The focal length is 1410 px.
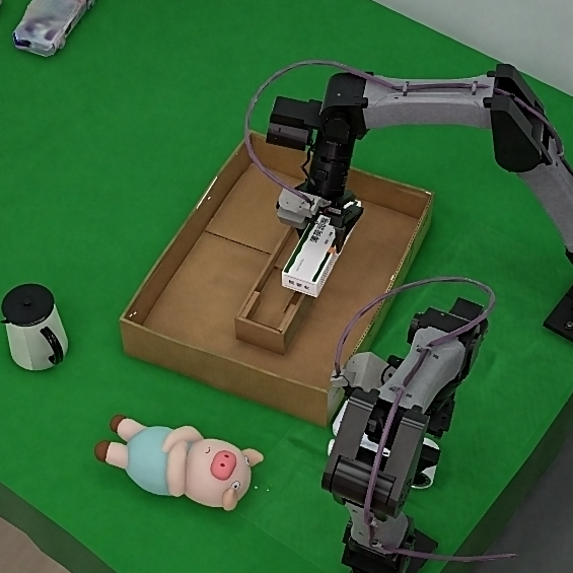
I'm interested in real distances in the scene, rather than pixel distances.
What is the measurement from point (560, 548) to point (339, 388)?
0.47m

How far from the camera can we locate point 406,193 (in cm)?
228.7

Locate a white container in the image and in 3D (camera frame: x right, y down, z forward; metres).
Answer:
(46, 351), at (-0.362, 0.098, 2.129)

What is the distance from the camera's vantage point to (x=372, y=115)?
6.410 feet

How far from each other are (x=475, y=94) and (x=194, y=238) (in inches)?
22.81

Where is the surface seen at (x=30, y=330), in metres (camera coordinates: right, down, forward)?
(-0.377, 0.064, 2.083)

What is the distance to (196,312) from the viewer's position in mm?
2210

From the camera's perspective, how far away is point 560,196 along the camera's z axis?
6.634ft

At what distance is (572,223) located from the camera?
6.766 ft

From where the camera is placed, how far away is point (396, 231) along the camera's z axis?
7.555ft

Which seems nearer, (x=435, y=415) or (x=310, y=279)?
(x=435, y=415)

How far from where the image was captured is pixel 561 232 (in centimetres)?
208.2

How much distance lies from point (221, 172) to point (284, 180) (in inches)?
5.03

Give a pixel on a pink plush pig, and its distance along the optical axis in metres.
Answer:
(173, 464), 1.951 metres

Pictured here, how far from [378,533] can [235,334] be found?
534 millimetres

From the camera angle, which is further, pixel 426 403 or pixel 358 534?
pixel 358 534

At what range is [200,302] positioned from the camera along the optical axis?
2.22 m

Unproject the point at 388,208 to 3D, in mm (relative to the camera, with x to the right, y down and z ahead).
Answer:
(169, -129, 2331)

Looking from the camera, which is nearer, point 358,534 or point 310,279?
point 358,534
